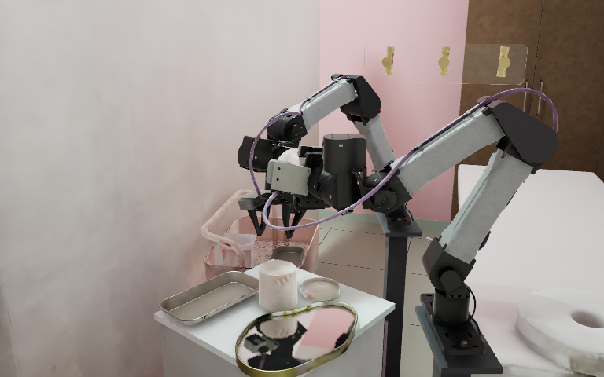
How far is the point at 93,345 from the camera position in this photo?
3.864ft

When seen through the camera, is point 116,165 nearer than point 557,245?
Yes

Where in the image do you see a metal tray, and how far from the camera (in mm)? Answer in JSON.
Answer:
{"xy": [205, 299], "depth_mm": 1148}

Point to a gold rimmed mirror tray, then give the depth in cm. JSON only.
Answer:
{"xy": [296, 355], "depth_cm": 93.6}

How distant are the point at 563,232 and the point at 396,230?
74.2 centimetres

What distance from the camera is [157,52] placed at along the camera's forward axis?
1337 mm

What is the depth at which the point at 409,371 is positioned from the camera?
2299 mm

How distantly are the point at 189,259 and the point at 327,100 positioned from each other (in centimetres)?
66.9

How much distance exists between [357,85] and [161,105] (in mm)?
509

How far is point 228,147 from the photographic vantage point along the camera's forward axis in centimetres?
181.6

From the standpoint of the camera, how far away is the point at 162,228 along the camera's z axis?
142.8cm

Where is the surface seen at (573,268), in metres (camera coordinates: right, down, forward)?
(0.808, 0.237, 1.571)

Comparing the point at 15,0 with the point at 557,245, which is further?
the point at 557,245

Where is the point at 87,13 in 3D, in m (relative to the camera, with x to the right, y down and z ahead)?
(-0.435, -0.355, 1.073)

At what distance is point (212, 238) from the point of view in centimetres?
148.1

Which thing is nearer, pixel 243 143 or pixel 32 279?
pixel 32 279

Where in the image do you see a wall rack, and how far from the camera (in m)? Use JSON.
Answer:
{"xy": [418, 64], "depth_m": 0.620}

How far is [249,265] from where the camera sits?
1.637 meters

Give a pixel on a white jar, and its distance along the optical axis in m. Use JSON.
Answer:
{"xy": [276, 282], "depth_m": 1.080}

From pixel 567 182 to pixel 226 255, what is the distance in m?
1.709

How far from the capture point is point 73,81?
3.439ft
